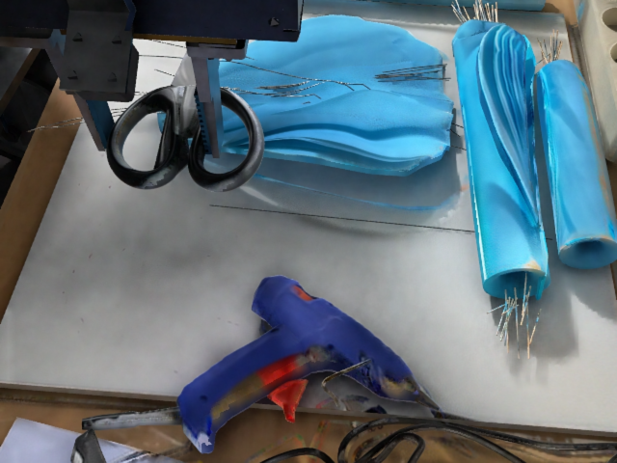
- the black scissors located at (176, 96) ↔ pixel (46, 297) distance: 165 millimetres
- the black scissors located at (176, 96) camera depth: 415 millimetres
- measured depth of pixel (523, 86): 519 millimetres
